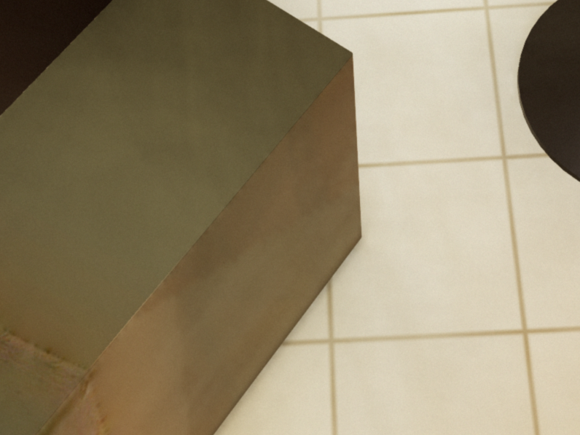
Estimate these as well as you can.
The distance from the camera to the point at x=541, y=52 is 40 inches.
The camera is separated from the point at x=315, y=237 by 32 inches.
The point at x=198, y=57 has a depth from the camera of 25 inches.
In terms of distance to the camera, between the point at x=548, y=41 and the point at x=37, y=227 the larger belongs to the point at x=548, y=41.
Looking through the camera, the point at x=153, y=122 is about 25 inches away.
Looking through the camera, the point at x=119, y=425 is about 26 inches away.
